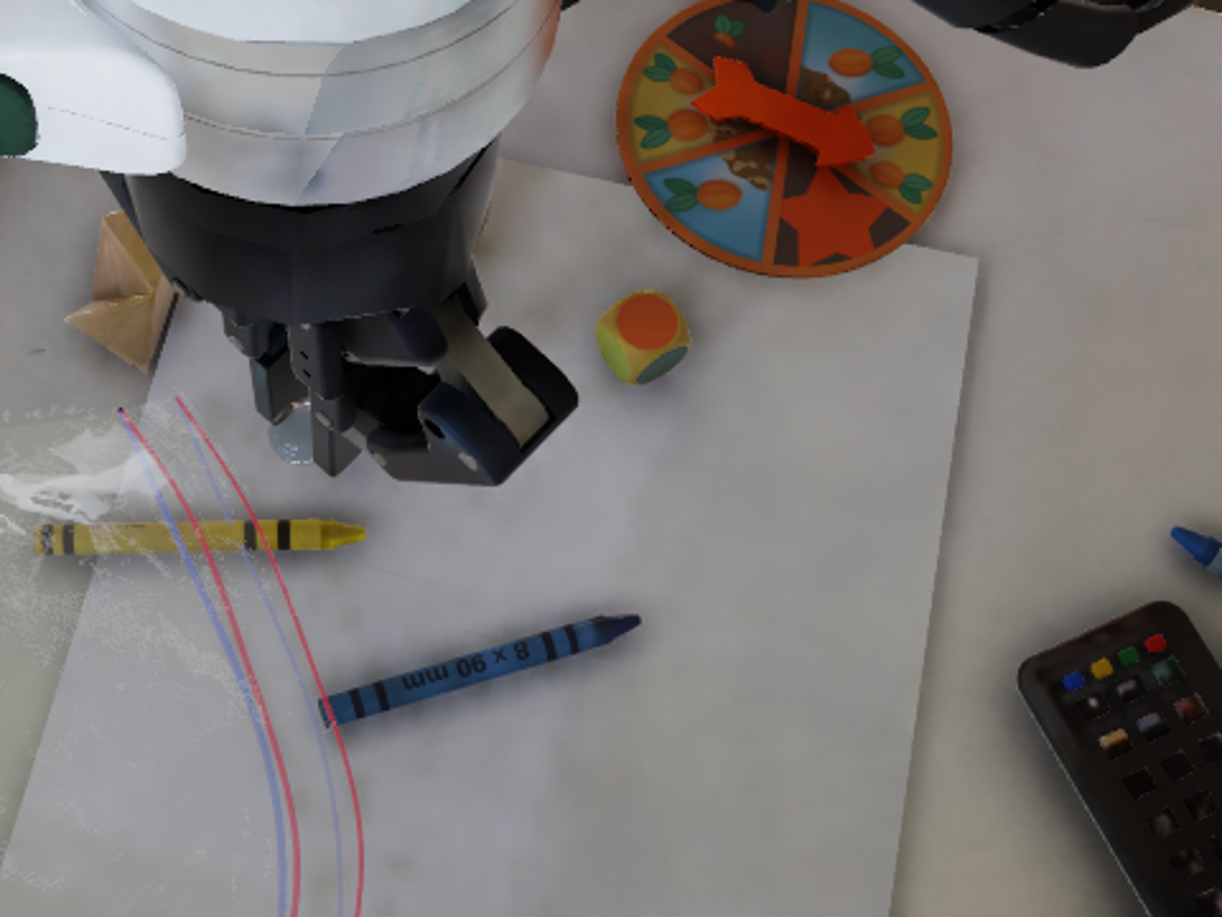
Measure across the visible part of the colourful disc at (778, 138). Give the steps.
True span: about 9.7 cm
Opposite edges: (616, 138), (951, 138)
Apparent span = 951 - 616 = 335 px
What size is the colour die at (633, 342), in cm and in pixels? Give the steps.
True span: about 2.5 cm
Opposite edges: (606, 361), (679, 312)
Apparent span = sqrt((679 - 606)^2 + (361 - 312)^2) = 88 px
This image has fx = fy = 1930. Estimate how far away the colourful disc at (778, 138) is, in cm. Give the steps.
Distance = focal length * true span / apparent span = 1930 * 9.7 / 335 = 55.9 cm
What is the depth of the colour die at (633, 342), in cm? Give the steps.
Distance = focal length * true span / apparent span = 1930 * 2.5 / 88 = 54.8 cm
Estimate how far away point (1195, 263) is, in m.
0.55
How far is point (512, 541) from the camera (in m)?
0.51
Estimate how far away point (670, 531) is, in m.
0.51
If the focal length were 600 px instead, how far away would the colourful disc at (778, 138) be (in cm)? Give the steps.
Distance = focal length * true span / apparent span = 600 * 9.7 / 335 = 17.4 cm
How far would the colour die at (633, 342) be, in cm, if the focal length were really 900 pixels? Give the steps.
Distance = focal length * true span / apparent span = 900 * 2.5 / 88 = 25.6 cm
